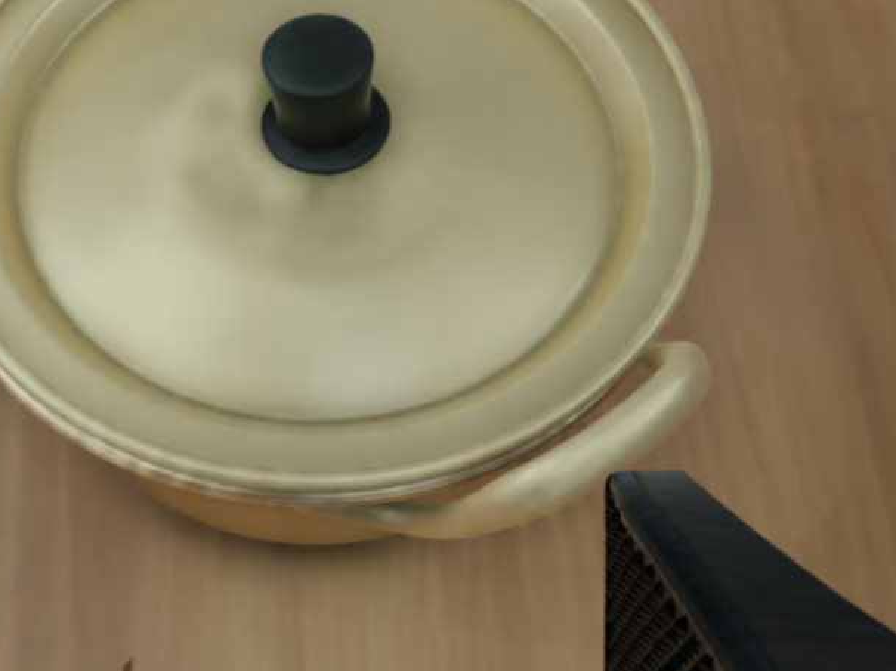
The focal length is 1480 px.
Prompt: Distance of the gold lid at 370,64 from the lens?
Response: ~30 centimetres.

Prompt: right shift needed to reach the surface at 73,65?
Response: No.

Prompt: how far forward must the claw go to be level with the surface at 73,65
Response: ~23 centimetres.

